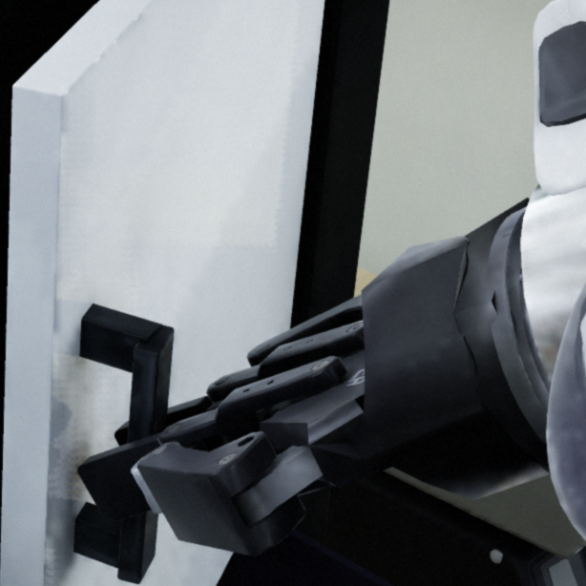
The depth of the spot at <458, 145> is 211.4 centimetres.
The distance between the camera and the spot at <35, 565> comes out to 66.4 centimetres.
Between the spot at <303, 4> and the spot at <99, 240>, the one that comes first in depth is the spot at <99, 240>.
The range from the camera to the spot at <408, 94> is 213.5 centimetres.
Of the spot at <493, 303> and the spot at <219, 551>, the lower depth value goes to the spot at <493, 303>.
